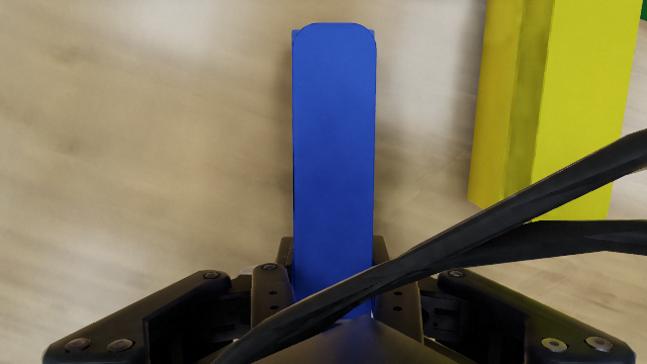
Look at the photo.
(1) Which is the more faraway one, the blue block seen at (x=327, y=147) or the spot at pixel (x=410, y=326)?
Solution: blue block seen at (x=327, y=147)
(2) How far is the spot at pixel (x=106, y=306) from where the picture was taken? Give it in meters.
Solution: 0.221
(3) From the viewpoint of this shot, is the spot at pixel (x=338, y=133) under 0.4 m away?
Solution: Yes.
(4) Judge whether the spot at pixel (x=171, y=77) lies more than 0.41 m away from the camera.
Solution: No.
